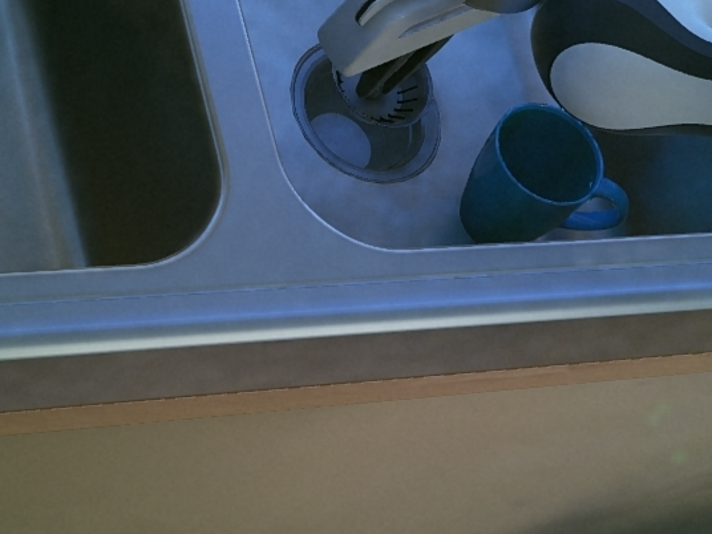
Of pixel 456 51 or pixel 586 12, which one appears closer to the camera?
pixel 586 12

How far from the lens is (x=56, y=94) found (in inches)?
53.49

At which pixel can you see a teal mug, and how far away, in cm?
(509,191), 139.5 cm

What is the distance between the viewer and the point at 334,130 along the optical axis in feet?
5.032

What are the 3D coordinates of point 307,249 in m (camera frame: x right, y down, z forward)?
(-0.027, -0.010, 1.165)

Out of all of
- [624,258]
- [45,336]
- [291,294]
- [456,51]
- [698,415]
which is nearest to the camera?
[45,336]

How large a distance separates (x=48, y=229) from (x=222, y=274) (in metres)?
0.232

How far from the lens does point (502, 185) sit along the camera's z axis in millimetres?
1397

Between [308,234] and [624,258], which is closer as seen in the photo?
[308,234]

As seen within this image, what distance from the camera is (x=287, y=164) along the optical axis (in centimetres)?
143.6

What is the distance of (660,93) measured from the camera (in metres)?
1.173

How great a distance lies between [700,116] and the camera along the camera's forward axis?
1.180 m

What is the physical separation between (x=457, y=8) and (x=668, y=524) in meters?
0.546

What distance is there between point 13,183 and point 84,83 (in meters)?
0.079

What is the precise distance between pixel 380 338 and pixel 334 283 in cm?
4.0

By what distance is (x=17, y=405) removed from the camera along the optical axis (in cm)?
105.4

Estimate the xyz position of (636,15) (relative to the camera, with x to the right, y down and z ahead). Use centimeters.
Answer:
(15.5, -13.9, 116.0)

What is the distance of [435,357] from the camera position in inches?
46.16
